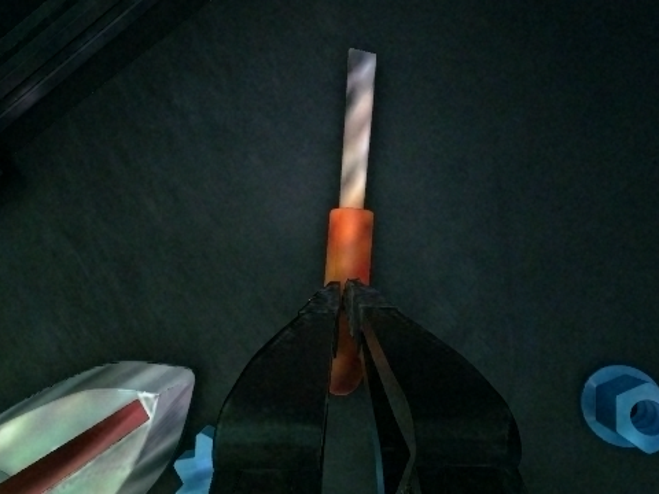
distance from camera to the blue hexagonal ring @ column 611, row 390 (meters)? ~0.132 m
Range to point column 571, row 50 (meters)? ~0.158 m
For this image, determine the depth of point column 387, row 174. (Unit: meters) ~0.160 m
Need depth of point column 343, row 40 from the camera. (Unit: meters) ~0.169 m
Give me the range from the camera to point column 0, row 479. (Unit: meters) ~0.131 m
How far back from the lens is point column 28, row 283 (meters)? ~0.171 m
